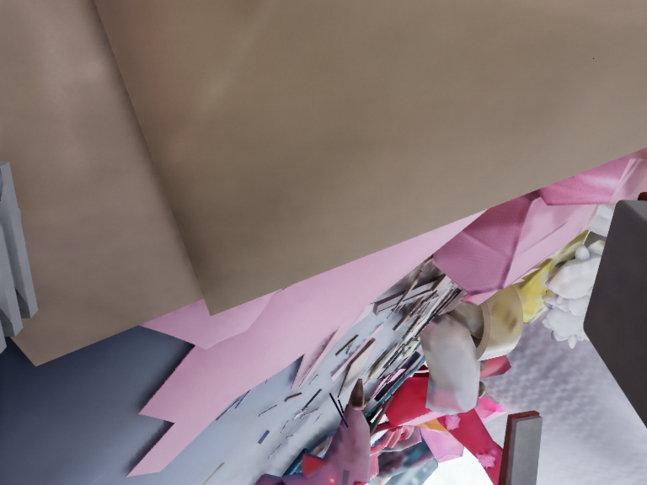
distance camera the point at column 505, row 55
Tell me briefly.
Somewhere near 135mm.
The point at column 143, row 330 — depth? Answer in a sentence.
I'd estimate 201mm.
Is the point at column 505, row 207 less than 500mm from the camera? Yes or no?
Yes
Find the depth of the point at column 569, row 79. Answer in a sentence.
It's 154mm away.
i need the depth for the point at column 314, row 143
Answer in a sentence.
I'd estimate 134mm.
which is deeper the point at column 271, row 413 or the point at column 69, row 111
Answer in a sentence.
The point at column 271, row 413, it's more distant.
Judging from the image, how far is the point at column 271, row 413 from the point at column 69, row 111? Tell me briefly.
Best guess: 357mm.
For the log: distance between the point at column 505, row 55 and the point at column 505, row 207? Tell me briefly.
Around 224mm, point to point.
